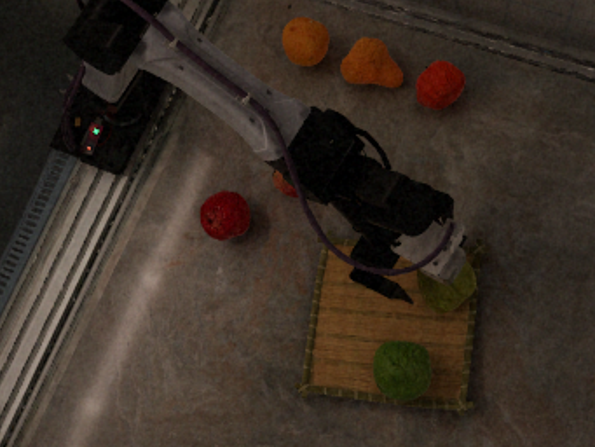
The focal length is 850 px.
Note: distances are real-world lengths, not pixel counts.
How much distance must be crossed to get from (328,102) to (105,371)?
48.7 cm

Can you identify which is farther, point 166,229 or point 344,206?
point 166,229

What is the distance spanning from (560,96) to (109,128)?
63.1cm

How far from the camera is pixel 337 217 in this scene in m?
1.166

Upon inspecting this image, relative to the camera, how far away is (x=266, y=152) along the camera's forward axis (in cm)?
87.5

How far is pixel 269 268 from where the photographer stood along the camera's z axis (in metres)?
1.160

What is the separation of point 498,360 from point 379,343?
14.8 centimetres

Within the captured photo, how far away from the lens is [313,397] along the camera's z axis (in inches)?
43.23

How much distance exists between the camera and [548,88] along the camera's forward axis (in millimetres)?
1172

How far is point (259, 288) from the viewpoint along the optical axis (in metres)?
1.153

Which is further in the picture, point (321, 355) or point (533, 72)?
point (533, 72)

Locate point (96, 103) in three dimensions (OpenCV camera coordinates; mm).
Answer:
(-265, -157, 1125)

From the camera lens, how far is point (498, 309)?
3.590 feet

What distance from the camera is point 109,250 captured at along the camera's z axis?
1.221m

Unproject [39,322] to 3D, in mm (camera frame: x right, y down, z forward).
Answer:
(-368, 140, 1192)

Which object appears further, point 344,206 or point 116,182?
point 116,182

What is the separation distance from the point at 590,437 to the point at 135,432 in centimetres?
57.6
